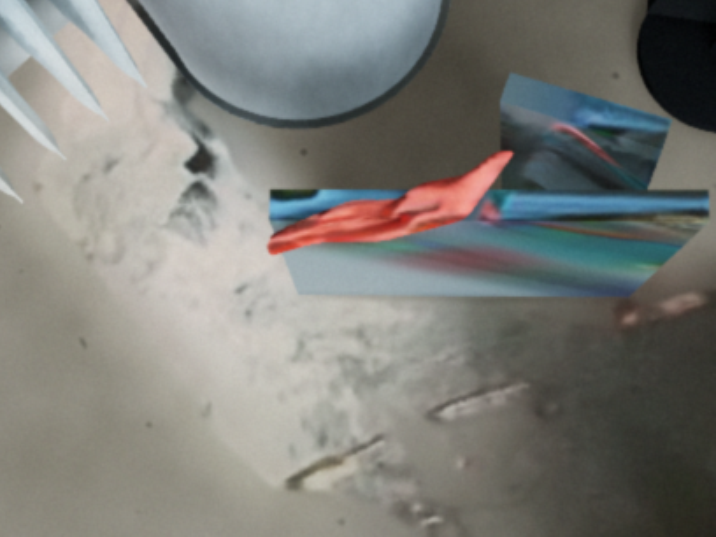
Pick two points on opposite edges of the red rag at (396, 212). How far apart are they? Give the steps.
Physical size: about 20.3 cm
Opposite edges: (272, 254), (492, 181)
Apparent size = sqrt((492 - 272)^2 + (254 - 181)^2) = 232 px
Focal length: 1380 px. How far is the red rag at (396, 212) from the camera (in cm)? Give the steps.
Depth = focal length * physical size / apparent size = 1380 * 20.3 / 232 = 120.8 cm
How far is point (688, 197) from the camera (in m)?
1.194
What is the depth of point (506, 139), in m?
1.322
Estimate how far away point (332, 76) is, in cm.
137.5
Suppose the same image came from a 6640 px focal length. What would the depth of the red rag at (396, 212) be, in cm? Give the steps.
Depth = focal length * physical size / apparent size = 6640 * 20.3 / 232 = 581.0 cm
